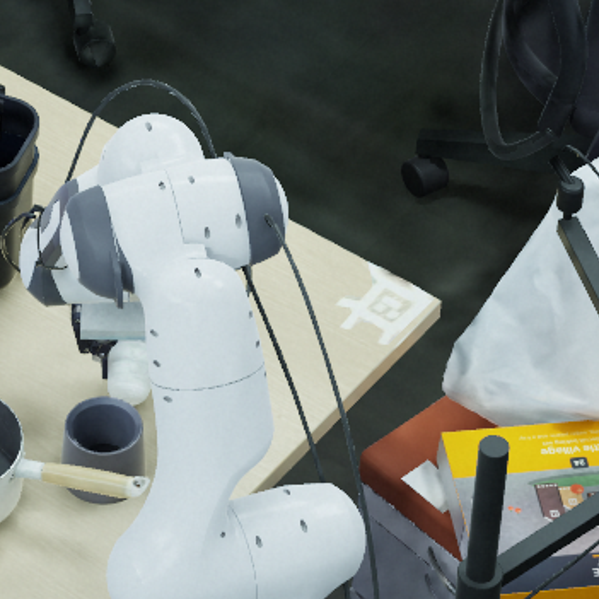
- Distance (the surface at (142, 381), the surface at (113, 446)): 0.08 m
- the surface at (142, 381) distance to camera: 4.39 m
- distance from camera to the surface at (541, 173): 5.81 m
